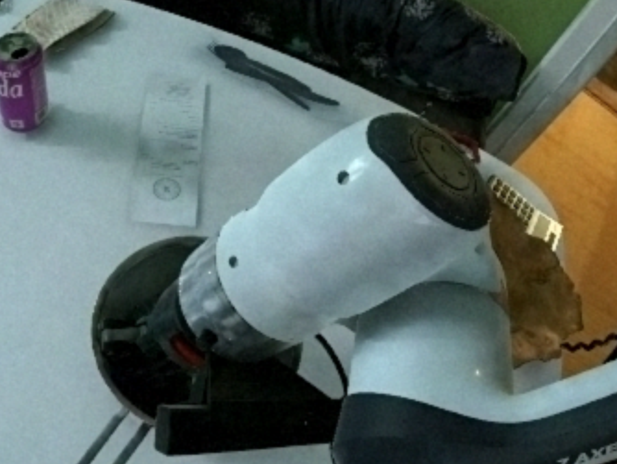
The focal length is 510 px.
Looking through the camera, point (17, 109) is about 52.1 cm away.
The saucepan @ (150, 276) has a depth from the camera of 45.3 cm.
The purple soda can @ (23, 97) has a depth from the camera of 50.9 cm.
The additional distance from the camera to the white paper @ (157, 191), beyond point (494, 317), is 31.2 cm.
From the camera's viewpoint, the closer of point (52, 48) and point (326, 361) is point (326, 361).
